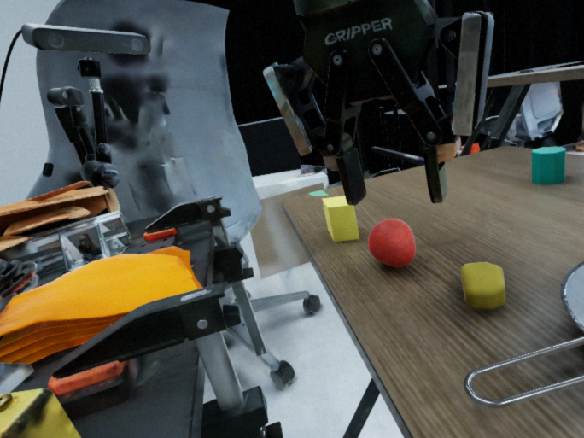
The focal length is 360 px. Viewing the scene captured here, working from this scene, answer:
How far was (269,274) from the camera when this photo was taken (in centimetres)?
195.7

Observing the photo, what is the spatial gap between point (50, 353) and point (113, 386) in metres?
0.075

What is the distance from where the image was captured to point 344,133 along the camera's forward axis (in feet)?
0.830

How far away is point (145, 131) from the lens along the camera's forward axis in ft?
2.751

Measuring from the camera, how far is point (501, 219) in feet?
1.156

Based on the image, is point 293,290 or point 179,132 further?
point 293,290

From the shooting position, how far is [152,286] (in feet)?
1.037

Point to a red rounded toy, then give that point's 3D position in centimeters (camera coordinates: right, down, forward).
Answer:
(396, 236), at (8.9, 1.4, 29.2)

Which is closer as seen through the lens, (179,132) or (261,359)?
(179,132)

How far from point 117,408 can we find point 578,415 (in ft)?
0.798

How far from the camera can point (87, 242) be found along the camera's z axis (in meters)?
0.457

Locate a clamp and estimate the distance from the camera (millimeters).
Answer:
(105,353), 239 millimeters

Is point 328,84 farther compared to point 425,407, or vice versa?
point 328,84

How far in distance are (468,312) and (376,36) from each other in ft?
0.607

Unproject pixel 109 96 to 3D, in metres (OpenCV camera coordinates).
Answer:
(-0.352, -0.245, 0.777)

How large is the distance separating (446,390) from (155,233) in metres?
0.395

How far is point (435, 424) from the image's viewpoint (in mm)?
166

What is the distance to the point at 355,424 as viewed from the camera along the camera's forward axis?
0.792 metres

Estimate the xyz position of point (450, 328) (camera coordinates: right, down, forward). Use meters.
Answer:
(0.103, 0.071, 0.223)
